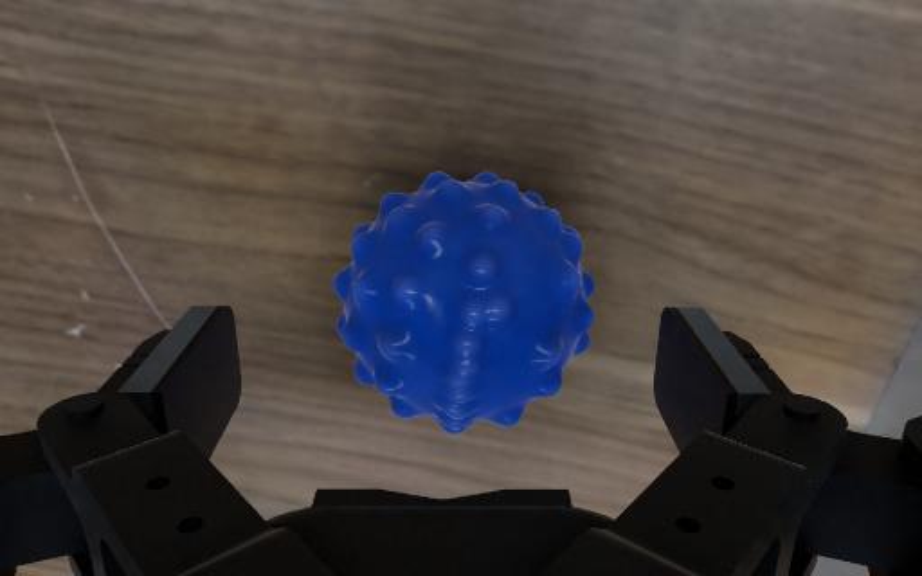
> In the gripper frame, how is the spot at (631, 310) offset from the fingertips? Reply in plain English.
It's 0.052 m to the right, 0.017 m down and 0.053 m forward in the gripper's frame.
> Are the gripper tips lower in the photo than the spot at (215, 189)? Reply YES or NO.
YES.
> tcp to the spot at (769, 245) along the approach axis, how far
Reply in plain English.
0.052 m ahead.
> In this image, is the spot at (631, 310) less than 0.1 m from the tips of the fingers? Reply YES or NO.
YES
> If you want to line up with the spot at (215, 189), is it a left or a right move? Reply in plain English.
Left, I think.
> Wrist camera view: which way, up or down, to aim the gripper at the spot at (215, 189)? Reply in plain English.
That's a move up.
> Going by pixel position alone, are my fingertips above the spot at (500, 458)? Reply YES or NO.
YES.
